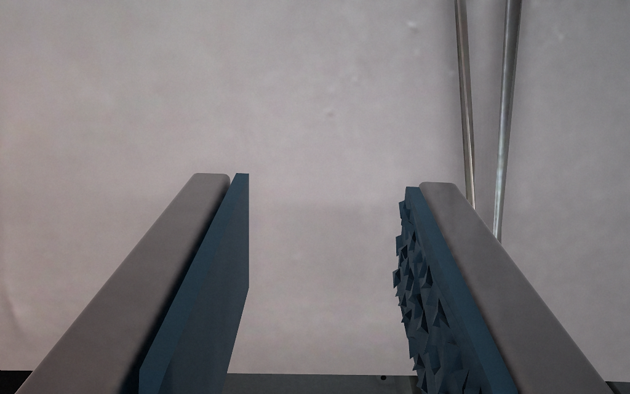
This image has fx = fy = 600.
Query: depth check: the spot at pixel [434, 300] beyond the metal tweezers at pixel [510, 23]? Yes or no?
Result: No
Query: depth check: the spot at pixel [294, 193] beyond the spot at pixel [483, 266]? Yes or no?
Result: Yes
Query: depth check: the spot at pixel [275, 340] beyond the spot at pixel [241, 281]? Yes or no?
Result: Yes
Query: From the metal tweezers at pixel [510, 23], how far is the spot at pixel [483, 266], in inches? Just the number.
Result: 3.0
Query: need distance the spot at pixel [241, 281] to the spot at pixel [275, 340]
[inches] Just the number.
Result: 2.7
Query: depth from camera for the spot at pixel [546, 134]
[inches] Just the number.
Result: 5.3
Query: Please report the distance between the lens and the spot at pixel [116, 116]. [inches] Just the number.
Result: 5.4
